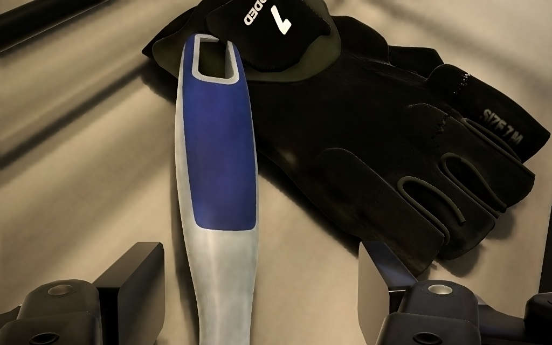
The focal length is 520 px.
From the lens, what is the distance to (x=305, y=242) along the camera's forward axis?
0.190m

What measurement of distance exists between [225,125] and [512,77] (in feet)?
0.783

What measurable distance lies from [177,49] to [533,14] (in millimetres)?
338

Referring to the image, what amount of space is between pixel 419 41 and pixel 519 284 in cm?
17.1

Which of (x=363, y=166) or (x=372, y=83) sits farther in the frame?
(x=372, y=83)

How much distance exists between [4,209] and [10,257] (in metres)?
0.018

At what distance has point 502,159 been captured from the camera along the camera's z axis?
217 mm

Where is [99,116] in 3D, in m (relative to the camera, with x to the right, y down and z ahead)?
(-0.068, -0.022, 0.199)

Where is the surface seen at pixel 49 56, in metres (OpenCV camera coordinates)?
(-0.093, -0.048, 0.213)

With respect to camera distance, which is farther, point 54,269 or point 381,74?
point 381,74

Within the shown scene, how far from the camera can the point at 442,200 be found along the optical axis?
198mm

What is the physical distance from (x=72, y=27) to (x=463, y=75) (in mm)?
178

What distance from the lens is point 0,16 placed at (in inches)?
5.94

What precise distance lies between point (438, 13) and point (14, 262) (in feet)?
1.036

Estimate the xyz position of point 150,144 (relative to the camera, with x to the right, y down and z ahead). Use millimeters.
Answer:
(-48, -11, 198)

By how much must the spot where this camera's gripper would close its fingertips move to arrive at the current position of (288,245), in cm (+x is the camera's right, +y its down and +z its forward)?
(0.9, -0.2, 5.0)

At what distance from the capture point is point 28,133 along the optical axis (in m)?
0.184

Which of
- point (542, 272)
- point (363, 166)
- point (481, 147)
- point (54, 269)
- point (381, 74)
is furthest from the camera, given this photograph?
point (542, 272)

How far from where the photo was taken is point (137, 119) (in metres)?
0.205

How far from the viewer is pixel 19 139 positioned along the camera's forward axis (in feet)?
0.593

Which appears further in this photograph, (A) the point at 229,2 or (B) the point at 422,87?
(B) the point at 422,87

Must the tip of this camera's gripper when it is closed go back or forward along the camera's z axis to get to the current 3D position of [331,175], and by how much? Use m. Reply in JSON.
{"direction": "forward", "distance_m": 0.049}

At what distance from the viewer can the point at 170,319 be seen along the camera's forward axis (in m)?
0.155

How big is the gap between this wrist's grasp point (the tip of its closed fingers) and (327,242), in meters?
0.062

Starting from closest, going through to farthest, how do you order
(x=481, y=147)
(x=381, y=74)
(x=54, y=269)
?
(x=54, y=269), (x=481, y=147), (x=381, y=74)

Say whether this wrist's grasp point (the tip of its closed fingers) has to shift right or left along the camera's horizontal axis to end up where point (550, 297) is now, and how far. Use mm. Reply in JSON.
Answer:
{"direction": "right", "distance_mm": 49}

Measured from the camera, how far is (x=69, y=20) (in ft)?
0.760
